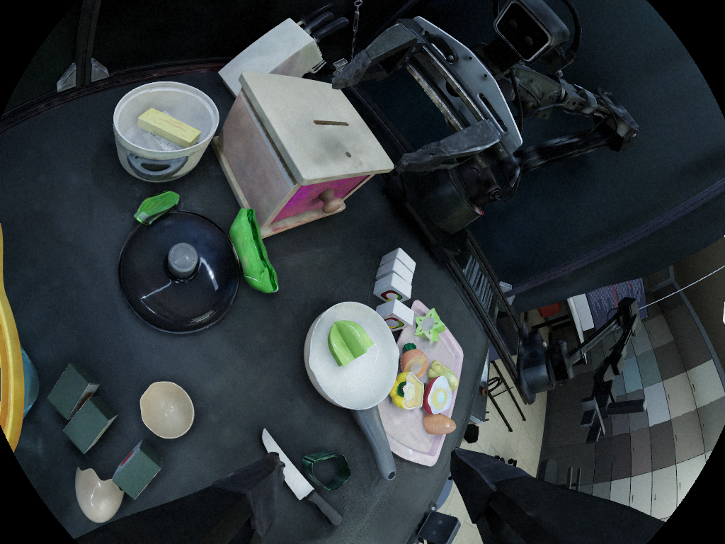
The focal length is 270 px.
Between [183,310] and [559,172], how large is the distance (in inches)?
28.95

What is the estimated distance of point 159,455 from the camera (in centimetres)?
13.5

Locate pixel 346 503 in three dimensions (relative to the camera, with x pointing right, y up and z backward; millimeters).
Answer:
(-17, -250, -218)

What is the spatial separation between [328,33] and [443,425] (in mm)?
572

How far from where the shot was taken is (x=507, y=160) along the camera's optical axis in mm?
409

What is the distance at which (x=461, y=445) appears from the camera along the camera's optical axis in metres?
1.49

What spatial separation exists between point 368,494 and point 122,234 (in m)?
0.37

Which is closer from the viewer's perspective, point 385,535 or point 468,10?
point 385,535

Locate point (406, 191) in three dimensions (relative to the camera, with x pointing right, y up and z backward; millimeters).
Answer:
(75, 139, -452)

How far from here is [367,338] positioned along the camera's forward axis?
28.6cm

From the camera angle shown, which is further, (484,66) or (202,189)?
(202,189)

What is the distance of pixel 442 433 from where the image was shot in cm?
31.7

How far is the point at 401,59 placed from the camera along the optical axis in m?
0.17

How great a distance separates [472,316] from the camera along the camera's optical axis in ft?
1.75

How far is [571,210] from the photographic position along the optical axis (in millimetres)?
490

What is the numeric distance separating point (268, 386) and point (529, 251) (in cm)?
67.5
